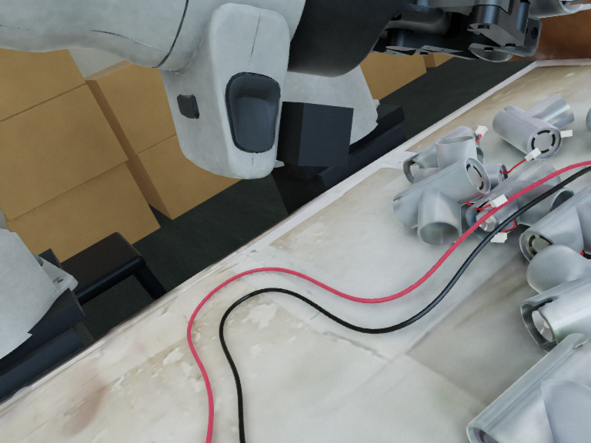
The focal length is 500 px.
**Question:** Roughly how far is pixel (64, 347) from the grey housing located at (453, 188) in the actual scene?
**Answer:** 15.5in.

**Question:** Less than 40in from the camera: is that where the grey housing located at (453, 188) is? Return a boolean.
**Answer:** True

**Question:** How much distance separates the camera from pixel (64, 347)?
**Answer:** 19.4in.

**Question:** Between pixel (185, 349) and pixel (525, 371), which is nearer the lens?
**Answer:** Pixel (525, 371).

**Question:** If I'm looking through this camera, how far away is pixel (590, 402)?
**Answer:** 8.2in.

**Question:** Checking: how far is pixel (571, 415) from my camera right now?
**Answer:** 8.2in.

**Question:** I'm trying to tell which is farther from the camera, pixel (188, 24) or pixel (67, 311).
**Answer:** Pixel (67, 311).

